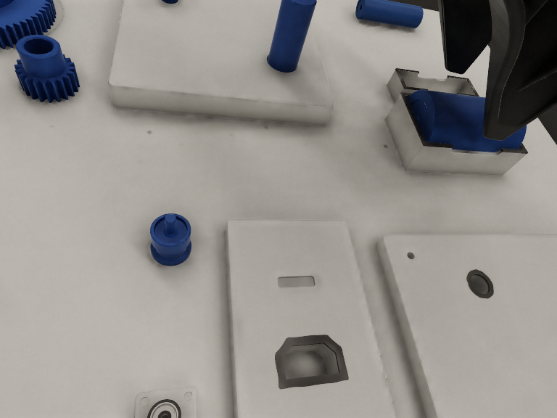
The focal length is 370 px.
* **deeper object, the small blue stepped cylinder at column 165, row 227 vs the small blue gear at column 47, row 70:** small blue gear
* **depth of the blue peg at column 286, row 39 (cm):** 18
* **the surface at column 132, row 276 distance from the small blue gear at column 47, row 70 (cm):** 10
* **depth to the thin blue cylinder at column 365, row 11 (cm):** 26
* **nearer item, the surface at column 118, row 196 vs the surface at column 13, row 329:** surface at column 13, row 329
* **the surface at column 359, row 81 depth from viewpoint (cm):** 23
